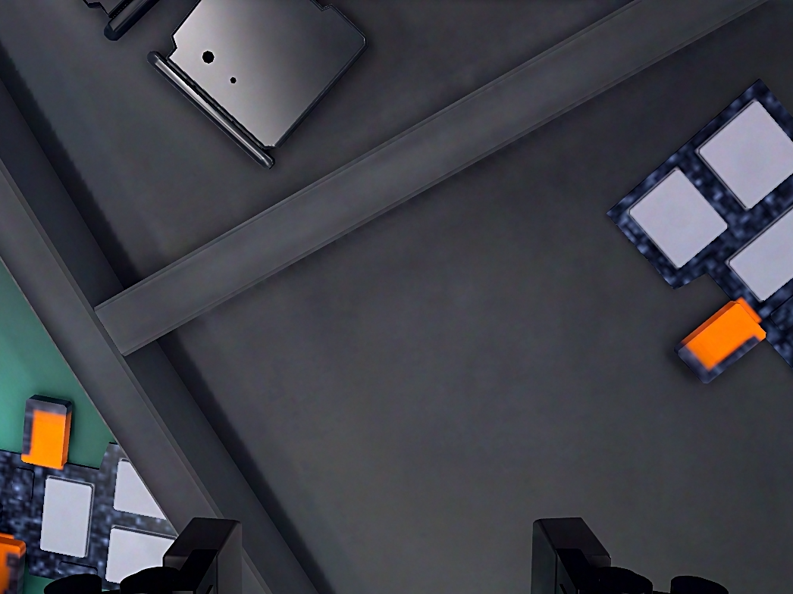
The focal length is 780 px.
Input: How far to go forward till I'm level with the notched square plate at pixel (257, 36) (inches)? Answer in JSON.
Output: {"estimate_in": 2.4}
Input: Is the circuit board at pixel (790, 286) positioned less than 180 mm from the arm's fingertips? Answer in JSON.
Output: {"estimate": true}
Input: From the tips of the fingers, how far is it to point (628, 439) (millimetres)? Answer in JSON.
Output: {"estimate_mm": 99}
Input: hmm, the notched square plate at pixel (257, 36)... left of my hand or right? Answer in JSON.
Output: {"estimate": "left"}
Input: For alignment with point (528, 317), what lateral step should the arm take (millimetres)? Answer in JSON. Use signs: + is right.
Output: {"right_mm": 37}
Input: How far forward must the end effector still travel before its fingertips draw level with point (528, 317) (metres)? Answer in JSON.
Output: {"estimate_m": 0.072}
